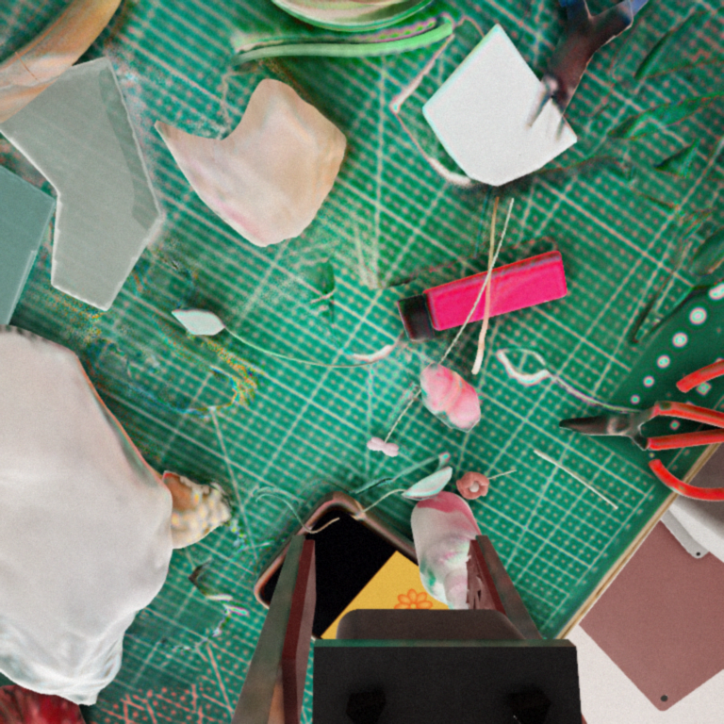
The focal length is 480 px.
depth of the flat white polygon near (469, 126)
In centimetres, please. 22 cm
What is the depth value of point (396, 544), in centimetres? 25 cm
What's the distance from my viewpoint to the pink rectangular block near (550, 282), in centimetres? 23 cm
